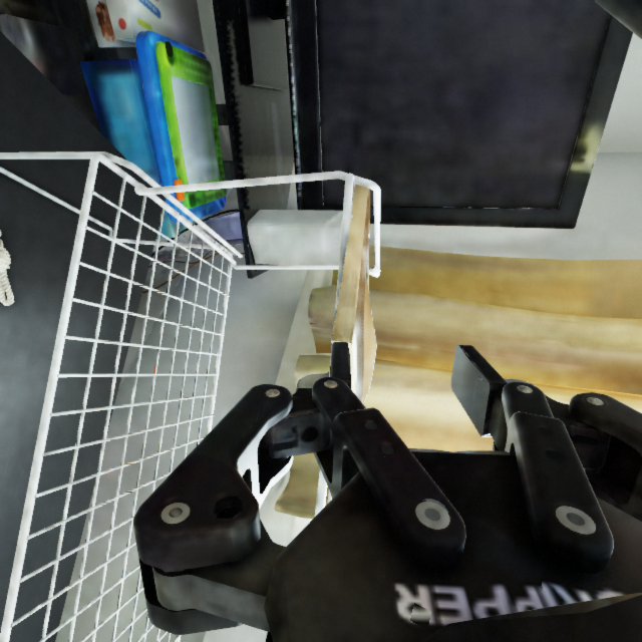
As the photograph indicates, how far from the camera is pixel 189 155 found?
0.774 meters

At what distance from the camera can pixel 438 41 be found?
70.5cm

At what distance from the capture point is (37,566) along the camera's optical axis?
464 millimetres

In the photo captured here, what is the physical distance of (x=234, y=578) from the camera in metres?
0.068

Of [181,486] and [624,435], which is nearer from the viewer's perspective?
[181,486]

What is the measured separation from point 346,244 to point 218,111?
94.6 cm

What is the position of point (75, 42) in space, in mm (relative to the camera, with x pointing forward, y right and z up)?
(863, -573, 650)

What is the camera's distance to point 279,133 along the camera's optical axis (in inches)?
37.46

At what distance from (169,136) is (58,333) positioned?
591 mm

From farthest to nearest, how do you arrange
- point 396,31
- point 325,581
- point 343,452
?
point 396,31, point 343,452, point 325,581

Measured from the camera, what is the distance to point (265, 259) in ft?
2.713

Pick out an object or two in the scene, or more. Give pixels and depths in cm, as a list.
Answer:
- white wire shelf [107,157]: 28.8 cm
- book [354,278]: 21.8 cm

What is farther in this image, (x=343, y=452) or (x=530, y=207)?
(x=530, y=207)

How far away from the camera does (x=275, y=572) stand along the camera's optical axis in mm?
65

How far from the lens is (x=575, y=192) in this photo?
2.502ft

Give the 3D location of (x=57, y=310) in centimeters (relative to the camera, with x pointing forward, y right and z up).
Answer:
(46.4, -33.1, 1.3)

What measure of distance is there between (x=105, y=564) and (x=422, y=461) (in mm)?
355

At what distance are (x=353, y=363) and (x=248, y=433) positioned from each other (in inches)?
5.09
